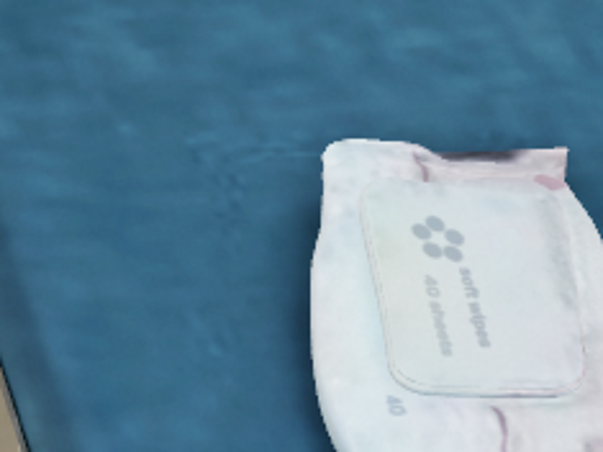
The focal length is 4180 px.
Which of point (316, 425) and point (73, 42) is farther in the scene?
point (73, 42)

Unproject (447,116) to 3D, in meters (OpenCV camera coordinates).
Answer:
(0.050, -0.037, 1.422)

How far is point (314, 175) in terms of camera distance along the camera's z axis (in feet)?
4.575

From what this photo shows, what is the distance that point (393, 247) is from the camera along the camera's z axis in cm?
132.5

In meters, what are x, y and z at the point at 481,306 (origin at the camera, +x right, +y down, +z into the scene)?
(0.056, 0.025, 1.309)

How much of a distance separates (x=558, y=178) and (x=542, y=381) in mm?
110

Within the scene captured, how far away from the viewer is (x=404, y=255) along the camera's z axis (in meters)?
1.323

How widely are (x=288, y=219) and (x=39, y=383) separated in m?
0.112

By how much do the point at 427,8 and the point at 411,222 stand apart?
0.487 ft

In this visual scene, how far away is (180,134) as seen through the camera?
4.607 ft

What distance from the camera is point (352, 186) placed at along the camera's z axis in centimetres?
135.1

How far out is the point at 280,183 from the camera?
1.390 meters

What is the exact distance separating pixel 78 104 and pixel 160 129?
0.098 feet

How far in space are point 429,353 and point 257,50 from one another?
0.187 metres

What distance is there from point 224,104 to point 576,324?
0.571 feet

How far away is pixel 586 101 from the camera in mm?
1433

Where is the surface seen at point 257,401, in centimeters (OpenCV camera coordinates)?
(-1.4, 5.5, 131.5)

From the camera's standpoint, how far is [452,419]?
1274 mm

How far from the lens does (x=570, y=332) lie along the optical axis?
1.302m
